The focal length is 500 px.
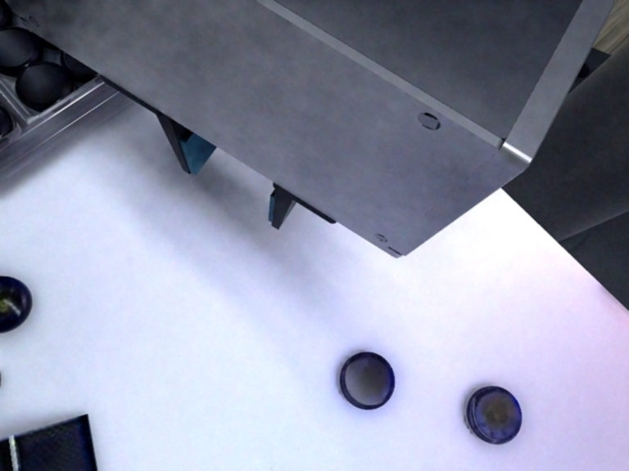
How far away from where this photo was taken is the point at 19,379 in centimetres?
27.3

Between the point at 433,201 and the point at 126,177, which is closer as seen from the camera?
the point at 433,201

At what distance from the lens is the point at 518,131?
0.291 ft

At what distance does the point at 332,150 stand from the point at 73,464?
9.01 inches

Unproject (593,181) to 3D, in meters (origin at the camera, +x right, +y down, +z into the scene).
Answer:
(0.304, -0.059, 0.548)

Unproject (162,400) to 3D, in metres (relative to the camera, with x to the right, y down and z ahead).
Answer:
(-0.084, 0.091, 0.278)

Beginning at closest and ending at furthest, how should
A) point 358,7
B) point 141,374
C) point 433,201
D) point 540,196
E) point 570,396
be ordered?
point 358,7 → point 433,201 → point 141,374 → point 570,396 → point 540,196

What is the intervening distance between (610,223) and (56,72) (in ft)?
2.552

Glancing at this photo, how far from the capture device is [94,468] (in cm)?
26.2

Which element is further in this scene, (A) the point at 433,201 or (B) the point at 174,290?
(B) the point at 174,290

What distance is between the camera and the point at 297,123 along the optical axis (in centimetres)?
12.1

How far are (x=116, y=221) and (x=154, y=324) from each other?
0.067 meters

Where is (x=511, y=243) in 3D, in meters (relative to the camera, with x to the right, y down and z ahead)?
(0.127, 0.005, 0.325)

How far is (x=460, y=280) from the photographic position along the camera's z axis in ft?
1.032

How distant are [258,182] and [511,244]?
0.168 m

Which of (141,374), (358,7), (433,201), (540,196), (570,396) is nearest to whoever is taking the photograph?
(358,7)

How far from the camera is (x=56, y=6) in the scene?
14.1cm

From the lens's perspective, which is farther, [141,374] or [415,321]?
[415,321]

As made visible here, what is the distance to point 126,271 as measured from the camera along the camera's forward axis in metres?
0.294

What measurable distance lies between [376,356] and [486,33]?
0.728 ft

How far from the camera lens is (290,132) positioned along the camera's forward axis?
12.8 cm

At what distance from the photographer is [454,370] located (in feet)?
0.982

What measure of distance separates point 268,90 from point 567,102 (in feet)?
1.815
